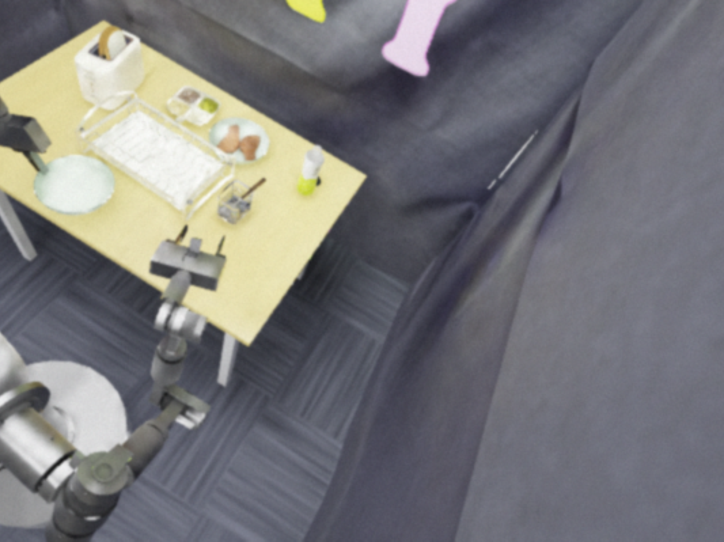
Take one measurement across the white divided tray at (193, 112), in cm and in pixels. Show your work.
Real size: about 16.3 cm
Edge pixels: (171, 97), (211, 117)
Apparent size = sqrt((211 - 171)^2 + (117 - 97)^2) = 45 px
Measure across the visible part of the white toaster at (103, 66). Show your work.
Real size: about 22.3 cm
Edge pixels: (77, 72), (142, 58)
Apparent size = sqrt((142 - 77)^2 + (72 - 58)^2) = 66 px
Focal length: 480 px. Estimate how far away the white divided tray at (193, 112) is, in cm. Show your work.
Depth = focal length * real size / apparent size = 480 * 16.3 / 45 = 173.9 cm
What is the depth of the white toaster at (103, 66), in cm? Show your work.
Depth = focal length * real size / apparent size = 480 * 22.3 / 66 = 162.2 cm
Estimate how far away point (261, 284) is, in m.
1.453
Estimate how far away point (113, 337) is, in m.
2.017
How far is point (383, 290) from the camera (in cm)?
243.5
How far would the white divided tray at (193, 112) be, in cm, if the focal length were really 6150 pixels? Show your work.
Depth = focal length * real size / apparent size = 6150 * 16.3 / 45 = 2227.7 cm
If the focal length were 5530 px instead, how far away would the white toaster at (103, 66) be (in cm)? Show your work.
Depth = focal length * real size / apparent size = 5530 * 22.3 / 66 = 1868.5 cm
